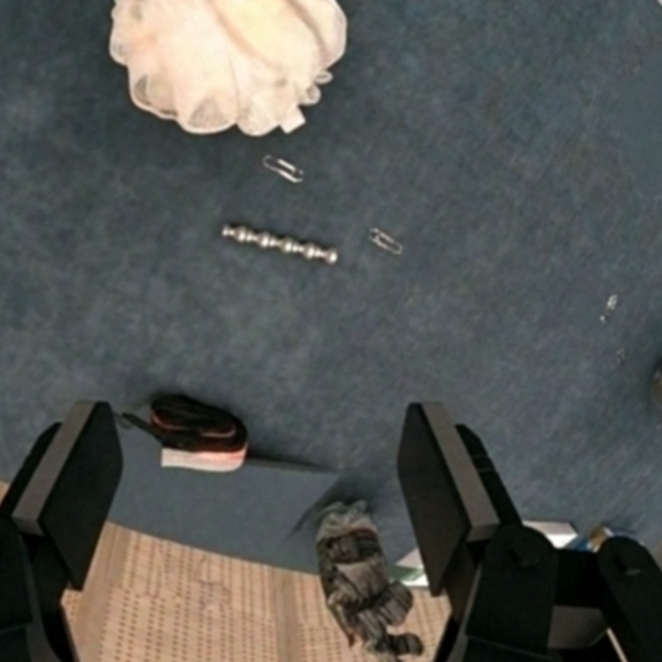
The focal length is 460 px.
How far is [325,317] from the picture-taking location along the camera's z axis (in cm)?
35.1

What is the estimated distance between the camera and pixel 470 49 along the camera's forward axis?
0.873 feet

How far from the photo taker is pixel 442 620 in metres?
1.05

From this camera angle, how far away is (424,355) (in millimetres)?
383

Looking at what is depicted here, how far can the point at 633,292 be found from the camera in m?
0.39

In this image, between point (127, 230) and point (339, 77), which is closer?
point (339, 77)

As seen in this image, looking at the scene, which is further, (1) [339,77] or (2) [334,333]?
(2) [334,333]

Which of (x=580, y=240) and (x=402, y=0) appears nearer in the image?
(x=402, y=0)

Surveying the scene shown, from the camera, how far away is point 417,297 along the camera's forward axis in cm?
35.5

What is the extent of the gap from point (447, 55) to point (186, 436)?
33.1 cm

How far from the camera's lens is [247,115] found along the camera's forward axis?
20.8 cm

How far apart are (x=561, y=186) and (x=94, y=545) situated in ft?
1.23

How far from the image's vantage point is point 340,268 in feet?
1.09

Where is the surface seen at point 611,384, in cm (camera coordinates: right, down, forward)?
(31.1, 5.6, 44.7)

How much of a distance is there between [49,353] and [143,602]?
705mm

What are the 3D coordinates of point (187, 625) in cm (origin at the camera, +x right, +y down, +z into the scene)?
(-28.6, 62.4, 80.3)

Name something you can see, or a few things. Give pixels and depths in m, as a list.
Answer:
- white bath puff (268, 37): 0.178 m
- plastic bottle (325, 528): 0.446 m
- beaded rod (284, 246): 0.307 m

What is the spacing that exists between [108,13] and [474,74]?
24.3 centimetres
